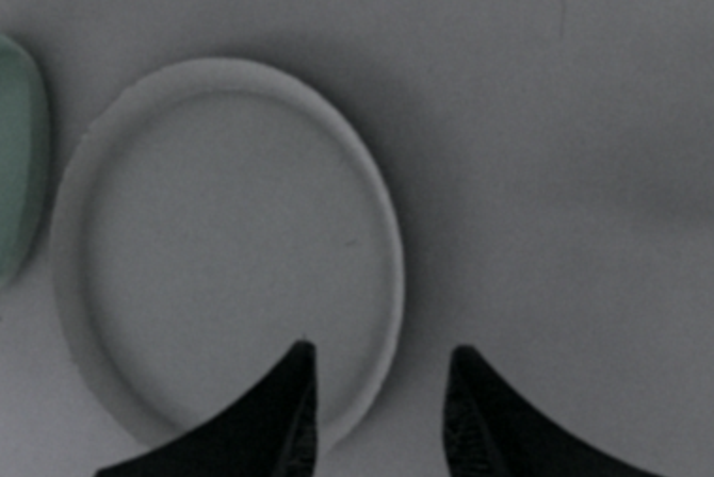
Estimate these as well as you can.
Operator: Looking at the image, is the point at x=119, y=434 situated on the gripper's left or right? Reply in plain English.
Robot: Left!
Operator: Depth to the point at x=119, y=434, please. Round it. Reply in plain English.
Robot: 9 inches.
Operator: Up or down, and how much, to bring the fingers in line with the point at x=119, y=434 in the wrist camera picture? Round it. Reply in plain English.
Robot: I'd say 4 inches down.
